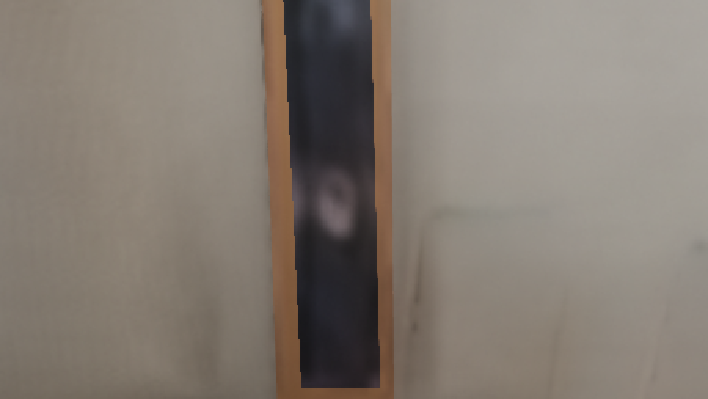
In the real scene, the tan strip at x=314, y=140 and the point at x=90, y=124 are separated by 0.029 m, point to point.
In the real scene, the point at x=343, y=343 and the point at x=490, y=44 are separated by 0.044 m, point to point.
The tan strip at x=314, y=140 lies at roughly 0.172 m from the camera.
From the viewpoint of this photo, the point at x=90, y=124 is 0.174 m away.
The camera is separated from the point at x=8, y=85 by 0.173 m.
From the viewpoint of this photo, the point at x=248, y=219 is 0.178 m away.
